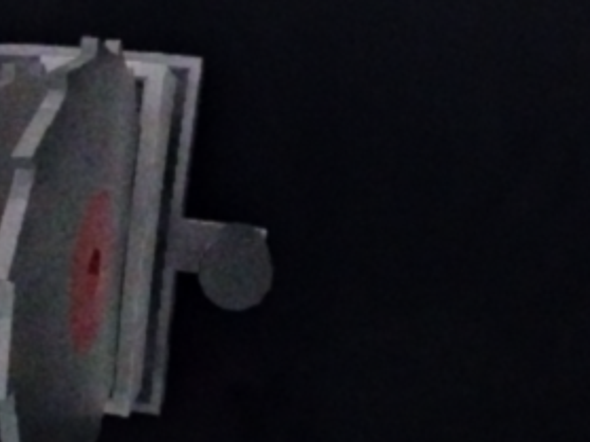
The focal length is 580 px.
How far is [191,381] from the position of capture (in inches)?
6.51

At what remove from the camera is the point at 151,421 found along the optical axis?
16.6 centimetres

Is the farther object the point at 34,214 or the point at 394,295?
the point at 394,295

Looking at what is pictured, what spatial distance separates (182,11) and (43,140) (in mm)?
96

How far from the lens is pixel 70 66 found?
8.2 cm

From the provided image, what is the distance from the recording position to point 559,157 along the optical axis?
16.8cm

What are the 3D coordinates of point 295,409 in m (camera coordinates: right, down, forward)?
(0.000, 0.057, 0.169)

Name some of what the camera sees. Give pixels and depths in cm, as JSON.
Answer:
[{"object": "large blade", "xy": [62, 388], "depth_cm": 9.3}]

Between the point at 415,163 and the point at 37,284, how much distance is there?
117mm

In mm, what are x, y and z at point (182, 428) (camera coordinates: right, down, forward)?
(-34, 64, 167)

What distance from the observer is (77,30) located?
0.499 ft

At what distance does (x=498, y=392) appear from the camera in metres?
0.17

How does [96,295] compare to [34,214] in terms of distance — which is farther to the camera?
[96,295]

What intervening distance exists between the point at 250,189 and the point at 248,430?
74 mm

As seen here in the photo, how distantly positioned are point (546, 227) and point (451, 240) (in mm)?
33

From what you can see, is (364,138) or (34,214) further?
(364,138)

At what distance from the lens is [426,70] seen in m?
0.16

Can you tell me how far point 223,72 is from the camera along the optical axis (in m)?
0.16
